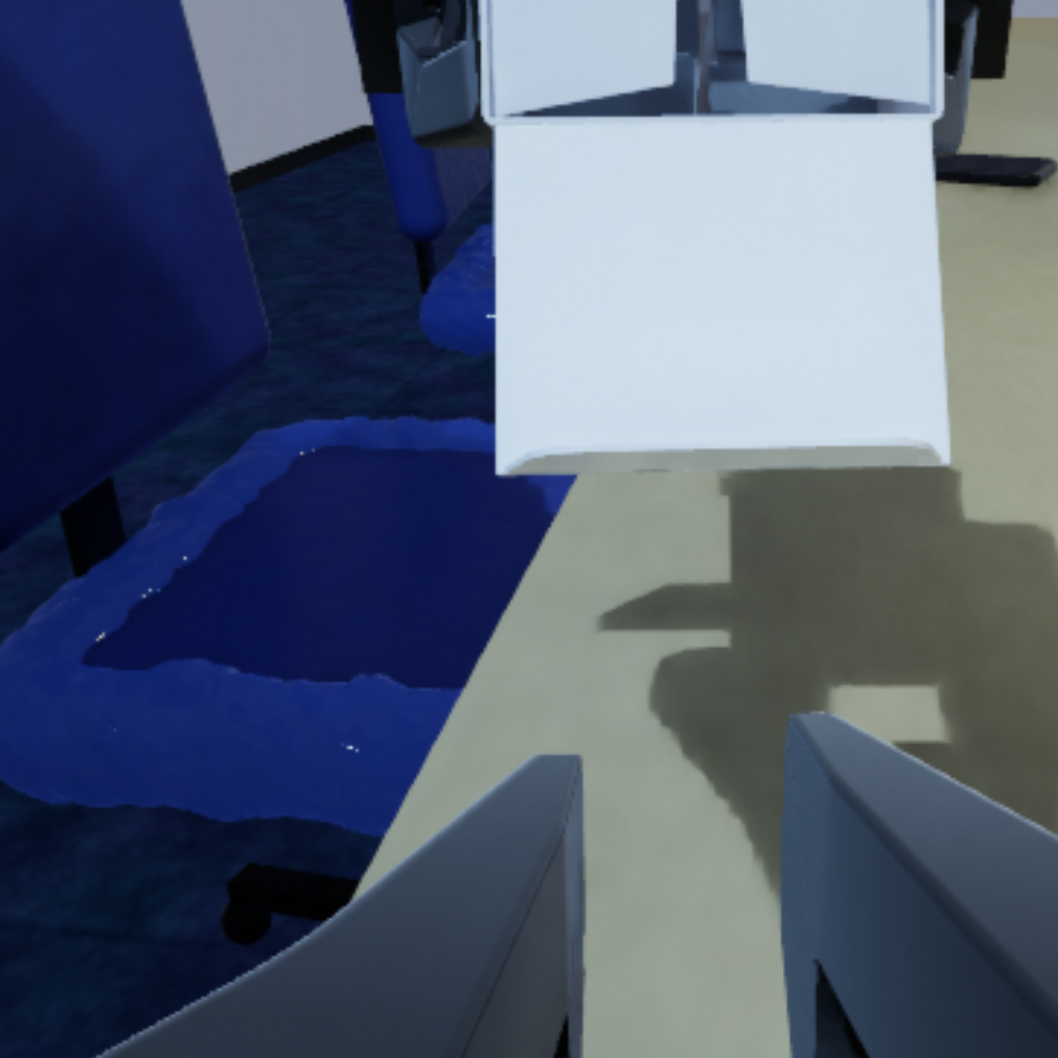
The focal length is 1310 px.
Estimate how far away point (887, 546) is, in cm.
34.6
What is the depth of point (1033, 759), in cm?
25.5
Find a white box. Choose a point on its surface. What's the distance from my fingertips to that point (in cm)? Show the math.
Where the fingertips would meet: pixel (682, 835), depth: about 7.8 cm
White box: pixel (802, 301), depth: about 8.5 cm
Forward = object depth - fingertip depth = 8.5 - 7.8 = 0.7 cm
Right of the fingertips: about 0.8 cm
Down from the fingertips: about -3.2 cm
Distance = sqrt(forward^2 + right^2 + down^2) = sqrt(0.7^2 + 0.8^2 + (-3.2)^2) = 3.4 cm
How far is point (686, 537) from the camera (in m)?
0.353
